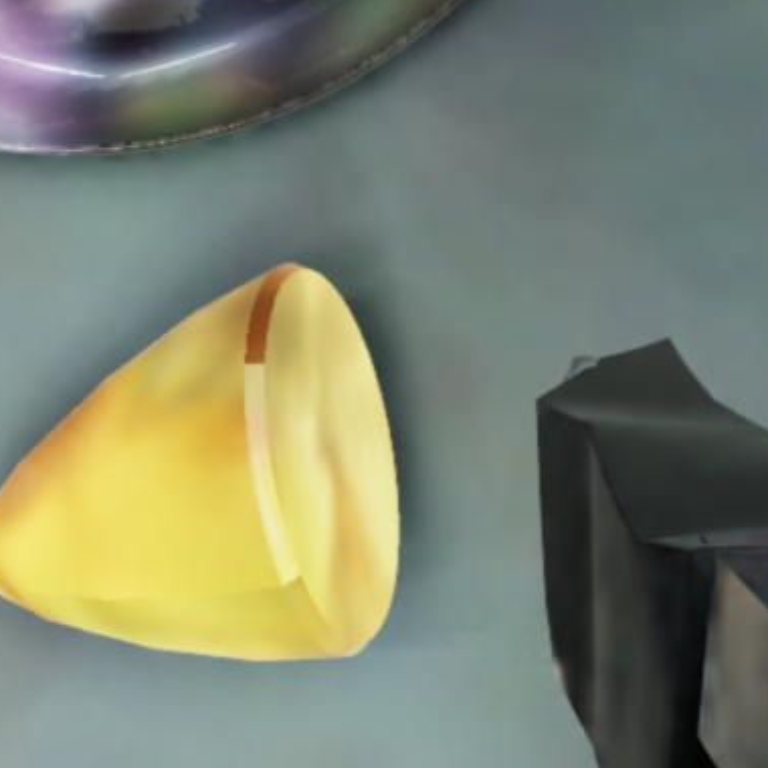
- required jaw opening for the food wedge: 3.8 centimetres
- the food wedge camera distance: 16.6 centimetres
